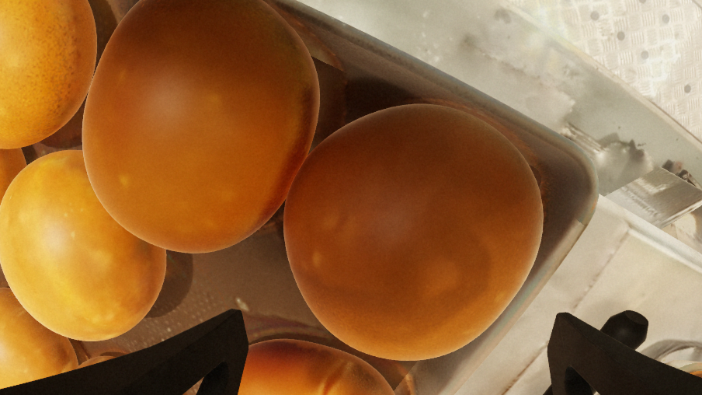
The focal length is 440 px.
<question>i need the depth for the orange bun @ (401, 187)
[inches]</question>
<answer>~5.0 in.</answer>
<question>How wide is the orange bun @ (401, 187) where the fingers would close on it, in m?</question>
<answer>~0.088 m.</answer>
